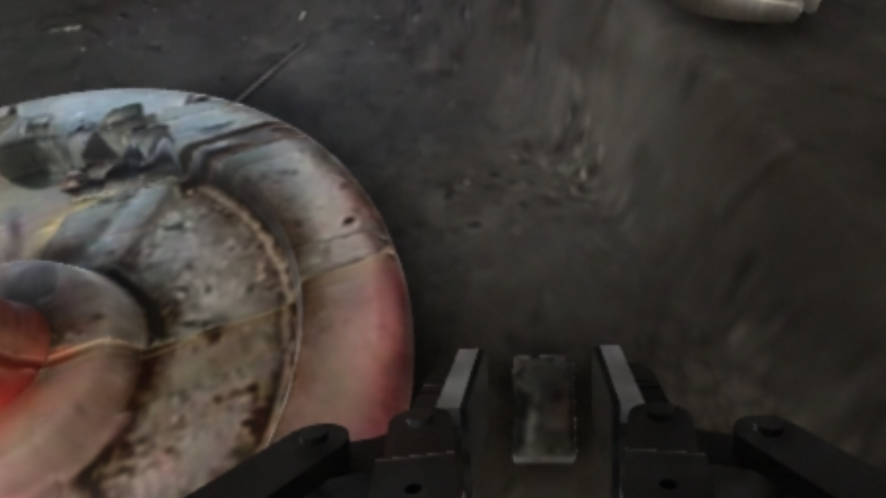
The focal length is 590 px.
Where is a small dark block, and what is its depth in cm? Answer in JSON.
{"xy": [553, 400], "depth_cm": 16.3}
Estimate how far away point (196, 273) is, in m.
0.181
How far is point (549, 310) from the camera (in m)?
0.187
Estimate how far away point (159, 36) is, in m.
0.261
